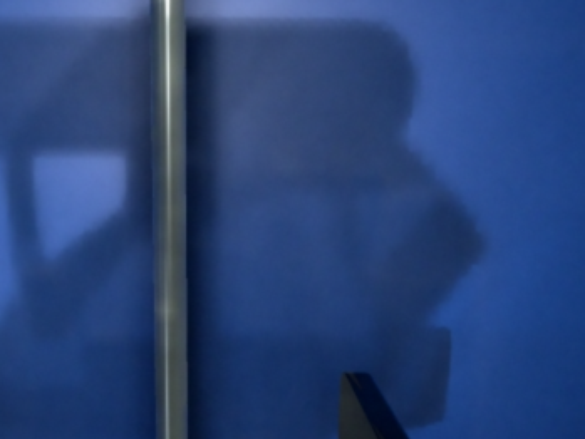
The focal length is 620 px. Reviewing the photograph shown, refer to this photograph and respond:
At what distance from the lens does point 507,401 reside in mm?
188

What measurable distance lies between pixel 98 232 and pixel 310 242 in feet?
0.19

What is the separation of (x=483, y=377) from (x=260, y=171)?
3.37 inches

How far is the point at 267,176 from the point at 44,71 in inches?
2.48

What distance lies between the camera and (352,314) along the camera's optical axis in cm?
17.6

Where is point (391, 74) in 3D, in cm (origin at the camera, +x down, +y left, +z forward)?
(-3.7, -2.5, 16.2)

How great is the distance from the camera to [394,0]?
0.16 metres

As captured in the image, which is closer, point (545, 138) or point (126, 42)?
point (126, 42)

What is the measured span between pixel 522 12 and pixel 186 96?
0.09 metres

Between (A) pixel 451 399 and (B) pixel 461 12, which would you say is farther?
(A) pixel 451 399

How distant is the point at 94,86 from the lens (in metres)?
0.15

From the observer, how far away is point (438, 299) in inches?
7.01

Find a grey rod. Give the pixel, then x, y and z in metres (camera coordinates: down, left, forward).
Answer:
[170,79], at (-0.033, 0.029, 0.145)

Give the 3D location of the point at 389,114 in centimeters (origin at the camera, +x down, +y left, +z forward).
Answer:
(-2.7, -2.4, 16.5)

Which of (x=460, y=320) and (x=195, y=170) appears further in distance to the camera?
(x=460, y=320)

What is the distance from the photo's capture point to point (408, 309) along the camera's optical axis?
178mm

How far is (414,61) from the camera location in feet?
0.53

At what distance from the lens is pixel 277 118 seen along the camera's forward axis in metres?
0.16
